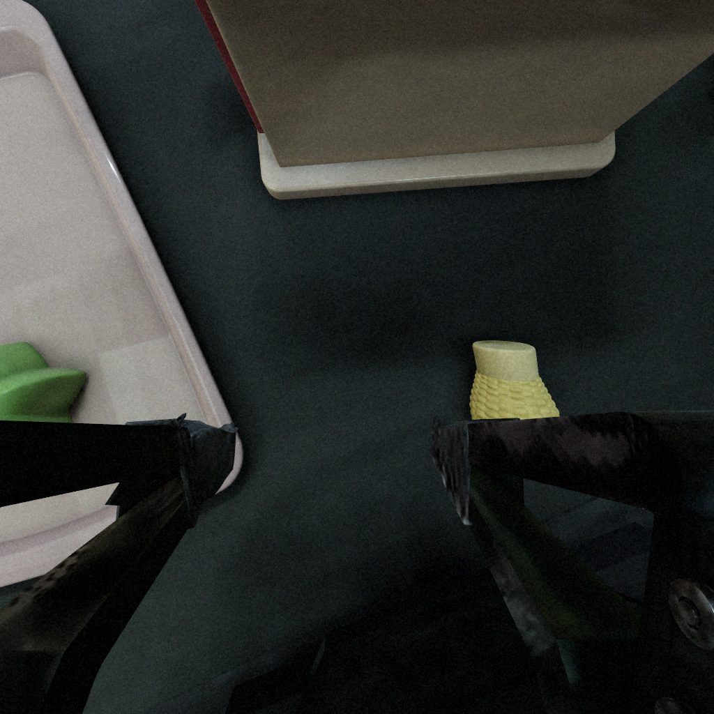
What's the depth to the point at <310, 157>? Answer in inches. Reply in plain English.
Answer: The point at <310, 157> sits 5.9 inches from the camera.
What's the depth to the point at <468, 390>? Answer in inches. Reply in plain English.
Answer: The point at <468, 390> sits 6.9 inches from the camera.
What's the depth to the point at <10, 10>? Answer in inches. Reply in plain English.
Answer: The point at <10, 10> sits 6.0 inches from the camera.
